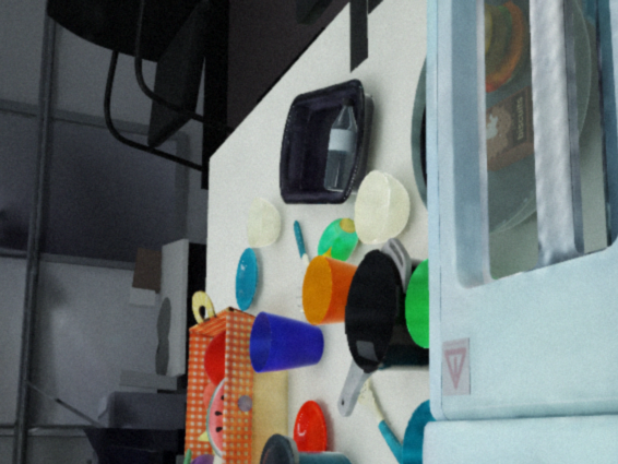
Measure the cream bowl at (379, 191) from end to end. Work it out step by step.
Actual span ≈ 8.2 cm
Endpoints: (381, 171), (381, 242)
Apparent span = 242 - 171 = 71 px
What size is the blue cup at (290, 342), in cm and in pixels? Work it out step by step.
Actual span ≈ 10.1 cm
Endpoints: (250, 342), (324, 342)
Apparent span = 324 - 250 = 74 px
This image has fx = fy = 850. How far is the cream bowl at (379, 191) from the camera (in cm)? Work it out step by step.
Depth = focal length · actual span / apparent span = 850 · 8.2 / 71 = 98.2 cm
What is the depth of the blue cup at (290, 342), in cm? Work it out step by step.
Depth = focal length · actual span / apparent span = 850 · 10.1 / 74 = 116.0 cm
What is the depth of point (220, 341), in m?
1.222
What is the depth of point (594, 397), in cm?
36.7
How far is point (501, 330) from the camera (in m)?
0.433
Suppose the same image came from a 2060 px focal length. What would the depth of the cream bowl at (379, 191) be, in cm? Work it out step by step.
Depth = focal length · actual span / apparent span = 2060 · 8.2 / 71 = 237.9 cm
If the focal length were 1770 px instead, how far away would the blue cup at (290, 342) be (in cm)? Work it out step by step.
Depth = focal length · actual span / apparent span = 1770 · 10.1 / 74 = 241.6 cm
